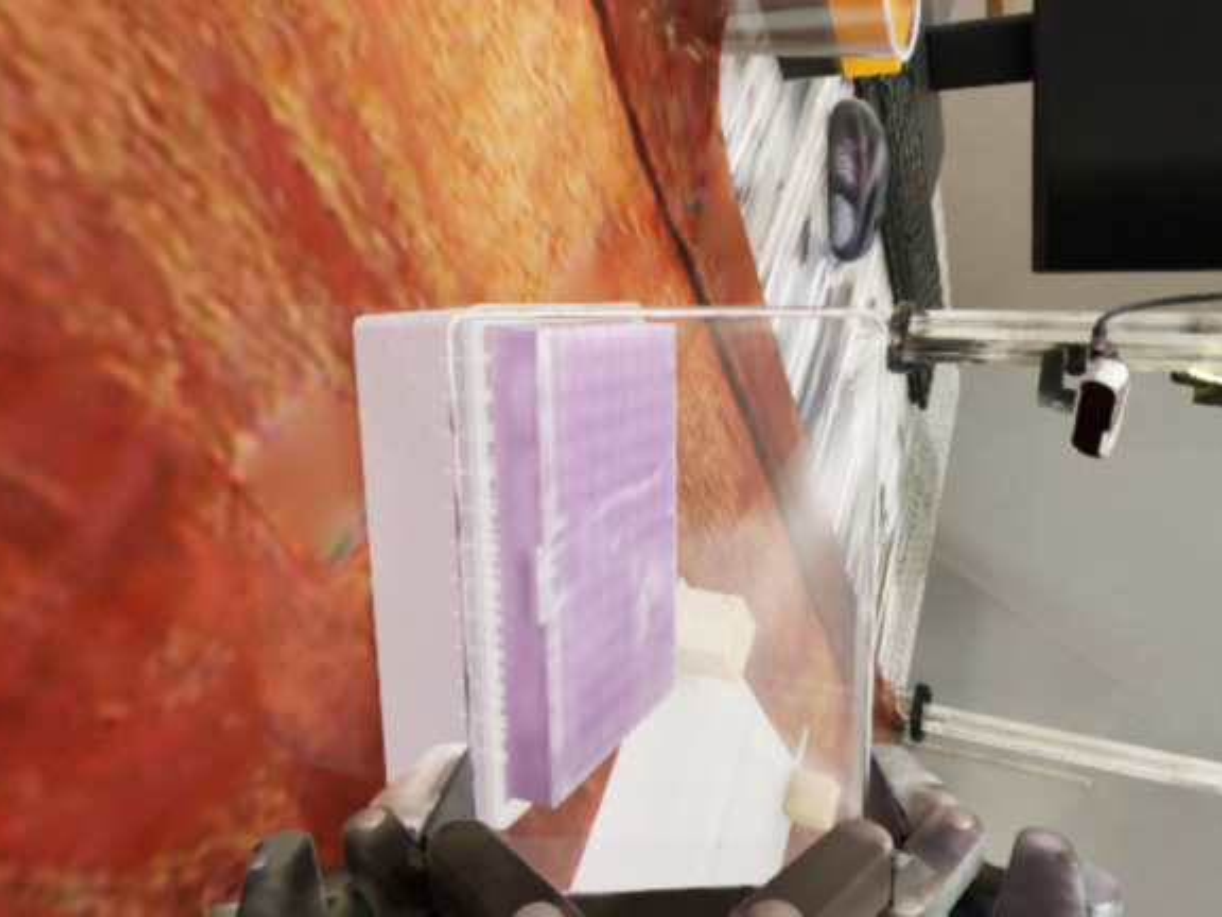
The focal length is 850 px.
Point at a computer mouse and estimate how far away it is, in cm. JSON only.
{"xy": [849, 196], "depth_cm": 55.3}
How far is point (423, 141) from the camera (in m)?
0.227
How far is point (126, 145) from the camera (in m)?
0.159
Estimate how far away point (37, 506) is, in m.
0.150
